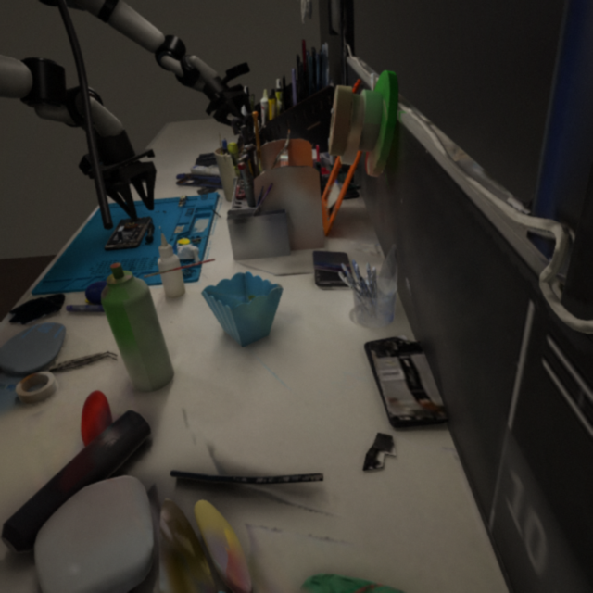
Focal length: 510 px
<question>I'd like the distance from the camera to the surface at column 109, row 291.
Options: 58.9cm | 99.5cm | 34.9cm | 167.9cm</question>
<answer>58.9cm</answer>
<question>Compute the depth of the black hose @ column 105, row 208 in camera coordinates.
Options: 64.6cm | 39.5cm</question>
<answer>64.6cm</answer>
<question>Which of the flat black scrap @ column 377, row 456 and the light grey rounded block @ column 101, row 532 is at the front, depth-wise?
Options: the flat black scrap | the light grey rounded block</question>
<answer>the light grey rounded block</answer>
